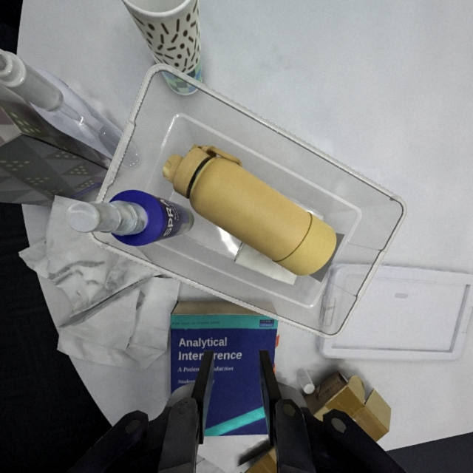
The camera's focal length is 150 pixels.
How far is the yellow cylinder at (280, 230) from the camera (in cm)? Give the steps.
Real size ≈ 20.7 cm
Edge pixels: (194, 173), (327, 261)
Size in the image = √((327 - 194)² + (261 - 173)²) = 159 px
Depth = focal length × real size / size in the image = 150 × 20.7 / 159 = 19.5 cm
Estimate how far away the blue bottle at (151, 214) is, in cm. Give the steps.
Real size ≈ 4.3 cm
Edge pixels: (151, 194), (153, 242)
Size in the image = √((153 - 151)² + (242 - 194)²) = 48 px
Depth = focal length × real size / size in the image = 150 × 4.3 / 48 = 13.4 cm
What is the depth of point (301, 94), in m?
0.271
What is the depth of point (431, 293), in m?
0.323
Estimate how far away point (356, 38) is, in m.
0.268
